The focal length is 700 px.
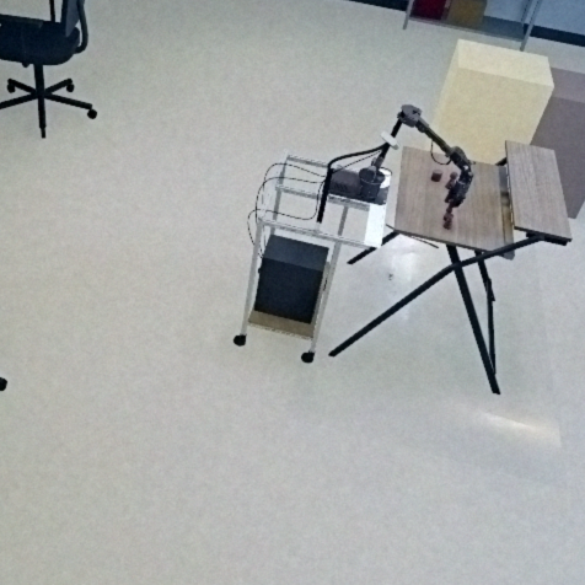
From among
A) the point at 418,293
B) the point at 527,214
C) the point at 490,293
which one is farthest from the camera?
the point at 490,293

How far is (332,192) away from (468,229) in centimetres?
53.2

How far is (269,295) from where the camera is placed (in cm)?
287.2

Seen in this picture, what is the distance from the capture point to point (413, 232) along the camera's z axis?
8.499ft

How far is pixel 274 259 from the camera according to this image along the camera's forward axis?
274.6cm

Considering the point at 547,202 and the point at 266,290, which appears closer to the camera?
the point at 547,202

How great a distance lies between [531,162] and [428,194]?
44.4 centimetres

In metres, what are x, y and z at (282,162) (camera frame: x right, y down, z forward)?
(-0.042, -0.531, 2.840)

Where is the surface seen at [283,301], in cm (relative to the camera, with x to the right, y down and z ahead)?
(-3.8, 3.8, 288.1)

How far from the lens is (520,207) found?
258.9 centimetres

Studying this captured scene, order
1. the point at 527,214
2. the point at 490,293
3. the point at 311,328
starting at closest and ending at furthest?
the point at 527,214 < the point at 311,328 < the point at 490,293

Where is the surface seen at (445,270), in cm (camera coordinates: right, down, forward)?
(57.2, -8.1, 264.8)

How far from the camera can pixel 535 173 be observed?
278.3 cm

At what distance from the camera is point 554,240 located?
250.2cm

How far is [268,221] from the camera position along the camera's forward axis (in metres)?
2.557

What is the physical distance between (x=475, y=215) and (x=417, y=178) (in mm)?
292

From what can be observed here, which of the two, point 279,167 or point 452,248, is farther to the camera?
point 279,167

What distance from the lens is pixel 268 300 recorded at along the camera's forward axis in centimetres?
289.1

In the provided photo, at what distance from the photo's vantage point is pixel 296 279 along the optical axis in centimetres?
278.9

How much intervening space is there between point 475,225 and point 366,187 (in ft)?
1.421

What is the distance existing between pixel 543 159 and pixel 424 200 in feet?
1.805

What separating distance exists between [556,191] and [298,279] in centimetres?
104.1

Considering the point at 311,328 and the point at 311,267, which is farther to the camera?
the point at 311,328
